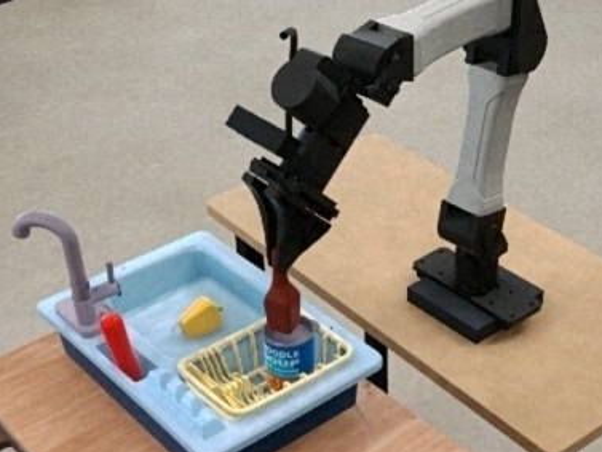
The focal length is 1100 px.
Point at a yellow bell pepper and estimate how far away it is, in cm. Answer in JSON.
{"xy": [208, 310], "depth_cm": 145.8}
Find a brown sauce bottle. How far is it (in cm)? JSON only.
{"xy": [283, 291], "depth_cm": 127.8}
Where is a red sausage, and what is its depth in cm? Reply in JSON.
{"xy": [122, 340], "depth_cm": 130.7}
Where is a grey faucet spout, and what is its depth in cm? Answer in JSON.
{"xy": [21, 222], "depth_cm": 133.0}
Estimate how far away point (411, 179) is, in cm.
191.6
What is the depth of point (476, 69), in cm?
141.4
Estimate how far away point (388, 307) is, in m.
1.616
